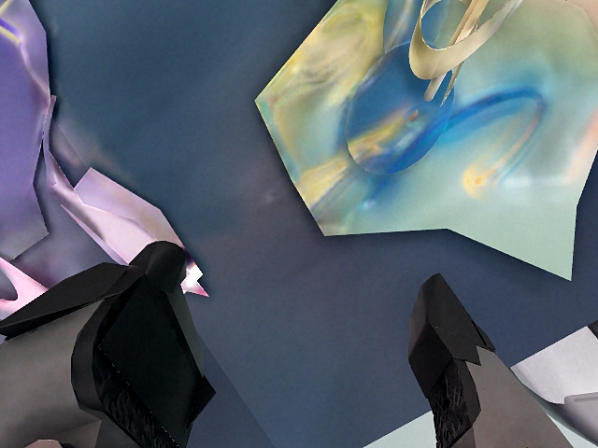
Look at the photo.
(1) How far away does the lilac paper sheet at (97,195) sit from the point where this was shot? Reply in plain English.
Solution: 0.156 m.
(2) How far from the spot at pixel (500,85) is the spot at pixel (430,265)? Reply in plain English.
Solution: About 0.098 m apart.
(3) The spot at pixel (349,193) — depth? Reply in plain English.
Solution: It's roughly 0.130 m from the lens.
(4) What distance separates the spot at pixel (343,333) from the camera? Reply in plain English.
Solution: 0.137 m, roughly.
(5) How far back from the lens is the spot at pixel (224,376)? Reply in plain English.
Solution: Looks like 0.147 m.
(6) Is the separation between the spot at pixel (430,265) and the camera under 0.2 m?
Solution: Yes
